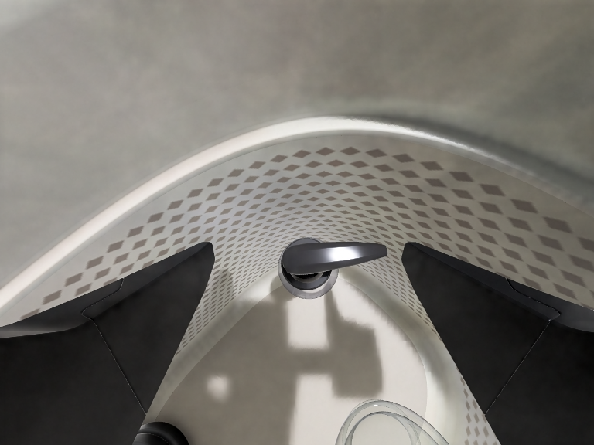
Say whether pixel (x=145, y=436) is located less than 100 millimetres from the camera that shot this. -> Nope.
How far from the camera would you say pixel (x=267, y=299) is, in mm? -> It's roughly 219 millimetres from the lens.
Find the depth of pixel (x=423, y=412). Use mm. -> Approximately 181 millimetres.
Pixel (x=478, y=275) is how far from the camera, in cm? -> Roughly 6.3 centimetres.
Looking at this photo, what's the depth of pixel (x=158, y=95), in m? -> Maybe 0.057 metres.
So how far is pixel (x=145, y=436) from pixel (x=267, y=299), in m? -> roughly 0.143 metres
